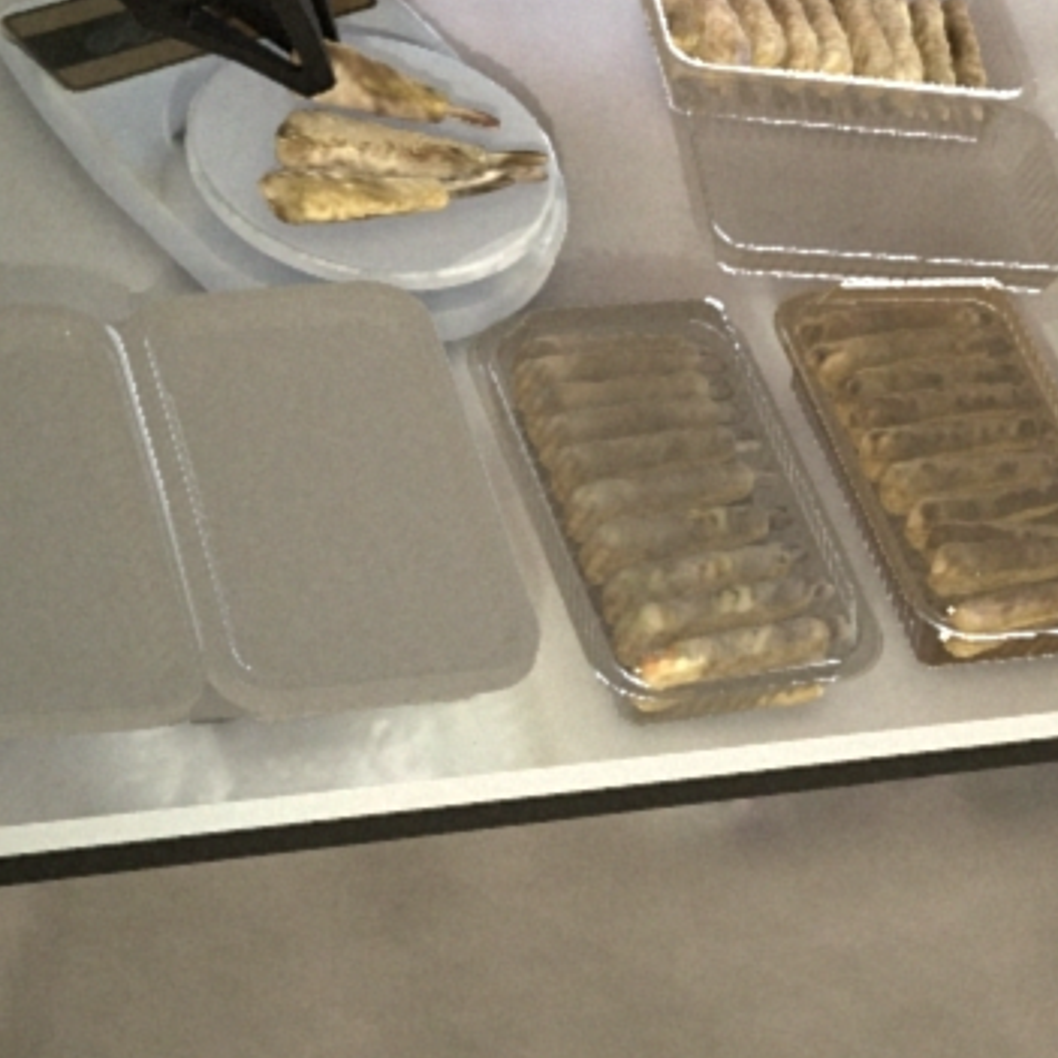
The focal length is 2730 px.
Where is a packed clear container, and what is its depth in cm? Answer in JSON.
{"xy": [975, 390], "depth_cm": 106.1}
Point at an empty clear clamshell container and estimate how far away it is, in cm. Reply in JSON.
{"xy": [311, 556], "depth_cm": 93.4}
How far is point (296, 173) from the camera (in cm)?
104.8
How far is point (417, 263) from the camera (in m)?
1.049
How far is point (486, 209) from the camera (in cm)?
108.5
